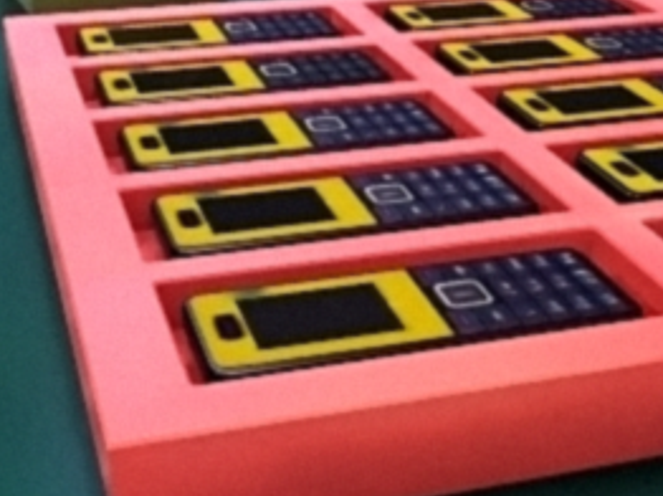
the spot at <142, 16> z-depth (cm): 65.0
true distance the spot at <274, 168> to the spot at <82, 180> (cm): 6.1
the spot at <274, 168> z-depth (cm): 45.2
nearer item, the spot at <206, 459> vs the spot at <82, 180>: spot at <206, 459>
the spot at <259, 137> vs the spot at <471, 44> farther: spot at <471, 44>
